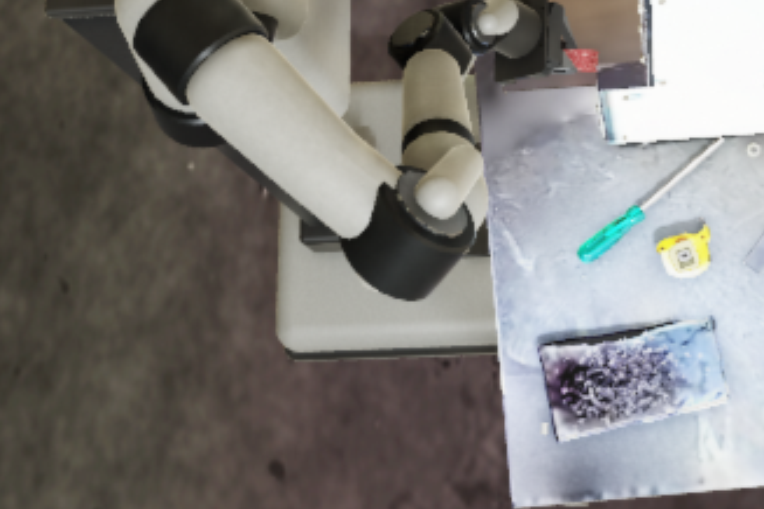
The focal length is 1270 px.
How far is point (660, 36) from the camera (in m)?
1.216
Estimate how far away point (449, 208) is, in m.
0.939
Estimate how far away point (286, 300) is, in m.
2.156
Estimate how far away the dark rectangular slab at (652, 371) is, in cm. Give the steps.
Physical span ≈ 20.3 cm
Endpoints: (547, 393), (721, 358)
Apparent span = √((721 − 547)² + (393 − 358)²) = 177 px
Distance = focal length × physical span / apparent span = 1270 × 20.3 / 177 = 145.7 cm
